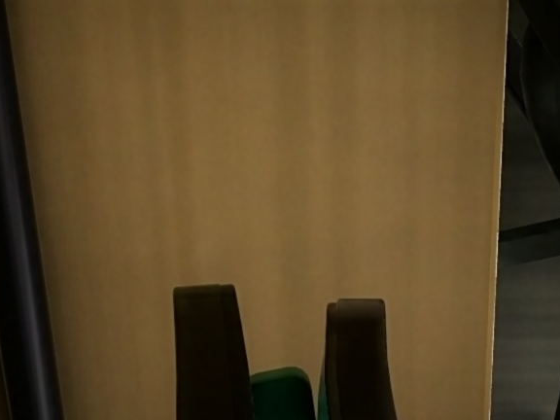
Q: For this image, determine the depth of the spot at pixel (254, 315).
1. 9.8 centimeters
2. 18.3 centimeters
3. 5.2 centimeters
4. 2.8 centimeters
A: 2
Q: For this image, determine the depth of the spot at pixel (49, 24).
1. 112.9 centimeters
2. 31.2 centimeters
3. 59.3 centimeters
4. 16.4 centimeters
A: 4
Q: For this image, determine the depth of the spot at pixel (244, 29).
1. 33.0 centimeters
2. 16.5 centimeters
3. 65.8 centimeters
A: 2
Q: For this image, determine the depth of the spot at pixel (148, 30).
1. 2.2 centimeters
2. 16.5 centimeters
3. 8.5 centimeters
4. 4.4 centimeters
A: 2
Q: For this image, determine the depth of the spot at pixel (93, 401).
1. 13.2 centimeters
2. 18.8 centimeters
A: 2
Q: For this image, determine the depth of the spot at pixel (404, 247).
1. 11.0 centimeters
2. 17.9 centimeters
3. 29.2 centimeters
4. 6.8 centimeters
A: 2
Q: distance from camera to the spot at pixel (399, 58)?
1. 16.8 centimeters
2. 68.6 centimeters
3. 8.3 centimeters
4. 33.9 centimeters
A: 1
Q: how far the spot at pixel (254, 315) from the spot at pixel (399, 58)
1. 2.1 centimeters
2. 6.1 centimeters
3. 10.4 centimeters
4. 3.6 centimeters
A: 2
